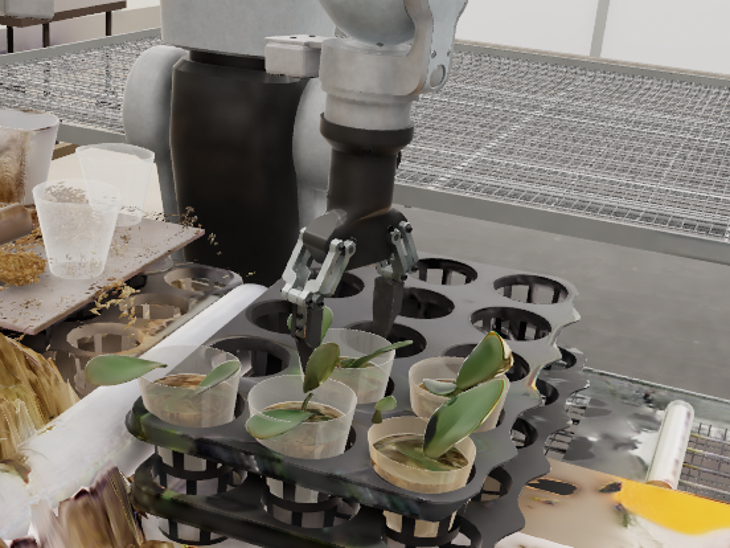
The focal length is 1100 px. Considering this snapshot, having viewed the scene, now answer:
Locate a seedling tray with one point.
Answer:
[214, 515]

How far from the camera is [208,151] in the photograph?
1264 millimetres

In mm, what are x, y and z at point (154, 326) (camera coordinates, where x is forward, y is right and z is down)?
(1020, -196, 49)

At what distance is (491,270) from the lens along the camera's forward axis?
3.695 ft

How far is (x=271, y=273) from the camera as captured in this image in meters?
1.352

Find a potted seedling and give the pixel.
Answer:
(188, 393)

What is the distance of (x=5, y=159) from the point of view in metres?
1.054

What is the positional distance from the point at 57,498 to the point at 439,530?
0.261 meters

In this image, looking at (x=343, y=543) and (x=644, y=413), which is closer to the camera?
(x=343, y=543)

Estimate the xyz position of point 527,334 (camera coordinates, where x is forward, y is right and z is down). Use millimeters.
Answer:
(2807, 409, 152)

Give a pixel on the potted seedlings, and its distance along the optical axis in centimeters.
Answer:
[439,454], 76.0 centimeters

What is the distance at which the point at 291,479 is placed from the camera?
75.6cm

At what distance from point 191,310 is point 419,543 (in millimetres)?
399

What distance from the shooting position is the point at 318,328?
820mm

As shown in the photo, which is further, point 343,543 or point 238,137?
point 238,137

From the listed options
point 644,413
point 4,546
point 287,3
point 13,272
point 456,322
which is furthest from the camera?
point 287,3

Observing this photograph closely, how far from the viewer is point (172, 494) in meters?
0.768

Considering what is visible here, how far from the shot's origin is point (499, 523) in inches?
30.32

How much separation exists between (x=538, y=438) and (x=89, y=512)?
0.366m

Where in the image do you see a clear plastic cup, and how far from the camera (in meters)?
[81,211], 0.947 meters

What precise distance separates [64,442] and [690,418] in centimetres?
59.1
